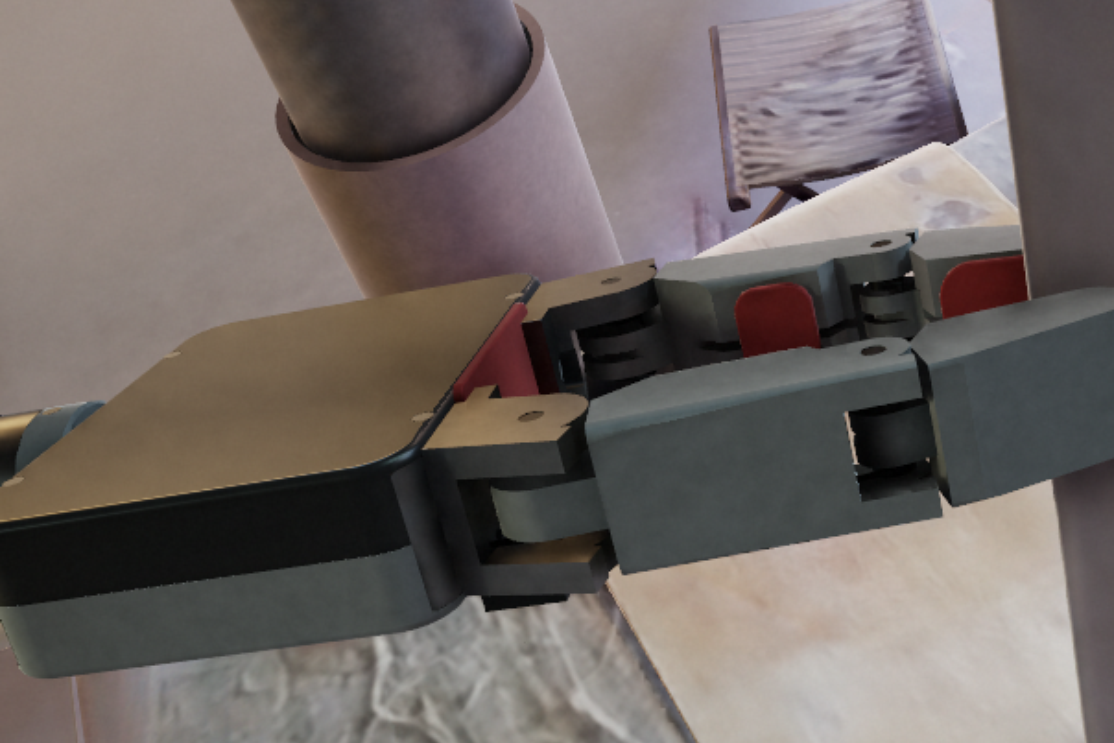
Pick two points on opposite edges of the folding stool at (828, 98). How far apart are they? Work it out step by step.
True size: about 25.8 cm
Edges: (719, 130), (949, 65)
Size in the image = sqrt((949 - 719)^2 + (130 - 65)^2) = 239 px
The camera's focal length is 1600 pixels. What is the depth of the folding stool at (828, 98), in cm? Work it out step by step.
Depth = focal length * true size / size in the image = 1600 * 25.8 / 239 = 172.7 cm
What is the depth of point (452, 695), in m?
0.68
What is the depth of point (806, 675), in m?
0.65
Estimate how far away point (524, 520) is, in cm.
35.3
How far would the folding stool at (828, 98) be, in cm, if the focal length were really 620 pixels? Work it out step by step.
Depth = focal length * true size / size in the image = 620 * 25.8 / 239 = 66.9 cm
